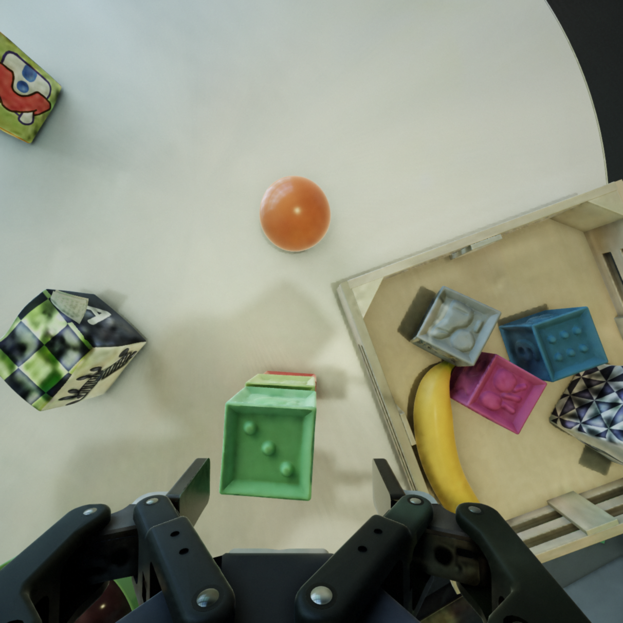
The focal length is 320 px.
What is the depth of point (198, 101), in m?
0.36
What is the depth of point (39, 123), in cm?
35.8
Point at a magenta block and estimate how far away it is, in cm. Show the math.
Location: (491, 391)
Endpoints: (479, 414), (509, 361)
Size in pixels = √((509 − 479)² + (414 − 361)²) = 61 px
Actual size ≈ 5.5 cm
Depth = focal length × actual size / size in pixels = 320 × 5.5 / 61 = 28.9 cm
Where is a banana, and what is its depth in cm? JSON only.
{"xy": [452, 491], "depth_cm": 30.1}
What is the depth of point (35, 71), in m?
0.33
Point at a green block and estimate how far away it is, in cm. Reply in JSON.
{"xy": [255, 445], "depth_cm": 19.0}
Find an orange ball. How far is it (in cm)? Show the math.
Location: (297, 225)
Endpoints: (295, 175), (295, 251)
Size in pixels = 251 − 175 = 76 px
Actual size ≈ 6.9 cm
Depth = focal length × actual size / size in pixels = 320 × 6.9 / 76 = 29.1 cm
